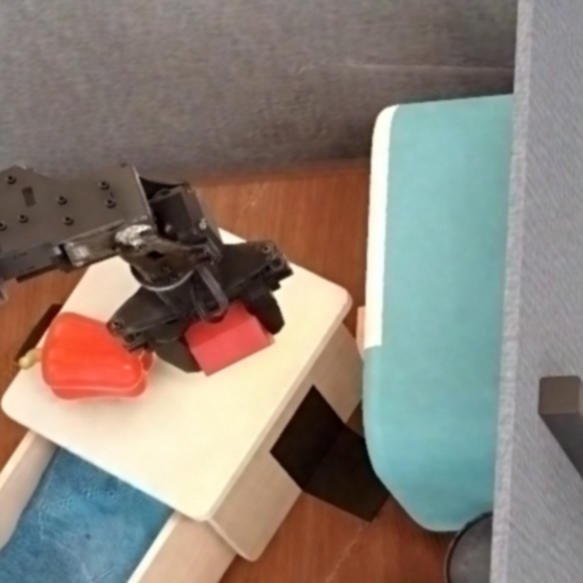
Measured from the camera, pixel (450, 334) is 2.15 m away.
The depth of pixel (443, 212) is 2.18 m.
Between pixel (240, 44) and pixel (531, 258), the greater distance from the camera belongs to pixel (240, 44).
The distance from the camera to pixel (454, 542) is 2.17 m.
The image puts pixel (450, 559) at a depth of 2.17 m.
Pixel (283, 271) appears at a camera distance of 2.15 m.
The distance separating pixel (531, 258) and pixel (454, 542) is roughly 0.22 m.
